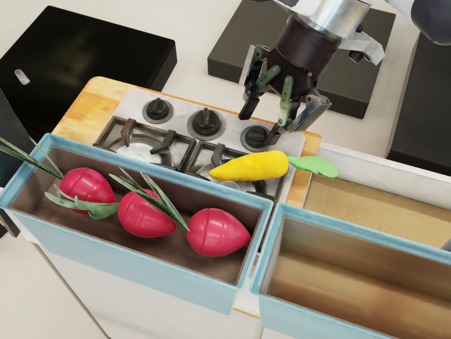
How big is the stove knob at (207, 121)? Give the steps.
Actual size: about 4.3 cm
Edge pixels: (196, 133), (215, 113)
Size in the image = sqrt((215 - 196)^2 + (133 - 113)^2) = 28 px
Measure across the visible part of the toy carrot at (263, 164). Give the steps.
Actual size: about 16.5 cm
Edge pixels: (215, 167), (329, 162)
Size in the image = sqrt((329 - 215)^2 + (167 - 162)^2) = 114 px
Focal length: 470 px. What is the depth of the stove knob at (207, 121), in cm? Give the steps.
Distance = focal length * actual size / size in the image = 470 * 4.3 / 28 = 72.2 cm
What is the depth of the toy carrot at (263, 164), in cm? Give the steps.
Distance = focal length * actual size / size in the image = 470 * 16.5 / 114 = 68.0 cm
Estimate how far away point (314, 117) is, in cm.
62.3
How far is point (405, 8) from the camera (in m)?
0.559
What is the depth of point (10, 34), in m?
1.705
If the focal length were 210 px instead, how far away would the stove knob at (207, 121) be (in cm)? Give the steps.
Distance = focal length * actual size / size in the image = 210 * 4.3 / 28 = 32.2 cm
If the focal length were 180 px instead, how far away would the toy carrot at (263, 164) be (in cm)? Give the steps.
Distance = focal length * actual size / size in the image = 180 * 16.5 / 114 = 26.1 cm
